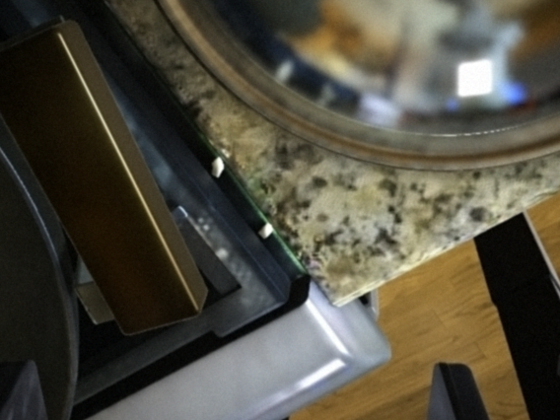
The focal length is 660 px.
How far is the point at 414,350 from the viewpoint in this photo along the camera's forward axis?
57.09 inches

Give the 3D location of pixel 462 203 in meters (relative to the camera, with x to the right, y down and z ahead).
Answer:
(0.083, -0.003, 0.300)

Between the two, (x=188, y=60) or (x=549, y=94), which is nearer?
(x=549, y=94)

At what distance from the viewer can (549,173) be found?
0.949 ft

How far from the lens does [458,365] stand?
123mm

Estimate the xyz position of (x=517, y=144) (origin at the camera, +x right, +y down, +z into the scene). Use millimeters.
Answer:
(102, -28, 283)

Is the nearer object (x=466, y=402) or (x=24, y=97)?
(x=466, y=402)

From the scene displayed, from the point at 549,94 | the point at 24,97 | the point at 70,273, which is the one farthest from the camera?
the point at 549,94

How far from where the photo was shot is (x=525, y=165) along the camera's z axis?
289 millimetres

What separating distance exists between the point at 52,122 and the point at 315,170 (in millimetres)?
161

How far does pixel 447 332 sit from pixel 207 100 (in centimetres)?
123.6

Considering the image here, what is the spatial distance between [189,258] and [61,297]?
11.1 centimetres

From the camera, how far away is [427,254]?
0.314 metres

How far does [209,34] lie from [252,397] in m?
0.179

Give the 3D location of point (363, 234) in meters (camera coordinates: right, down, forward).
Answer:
(0.039, 0.011, 0.312)

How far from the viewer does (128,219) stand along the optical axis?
0.164m

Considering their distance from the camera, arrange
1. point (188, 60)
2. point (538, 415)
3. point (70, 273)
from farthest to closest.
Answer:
1. point (538, 415)
2. point (188, 60)
3. point (70, 273)

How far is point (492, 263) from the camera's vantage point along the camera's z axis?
0.796m

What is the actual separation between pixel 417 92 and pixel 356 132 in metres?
0.038

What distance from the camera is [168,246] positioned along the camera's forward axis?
0.167m

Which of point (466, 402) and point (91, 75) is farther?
point (91, 75)

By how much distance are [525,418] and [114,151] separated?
154.6cm

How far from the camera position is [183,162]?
11.12 inches
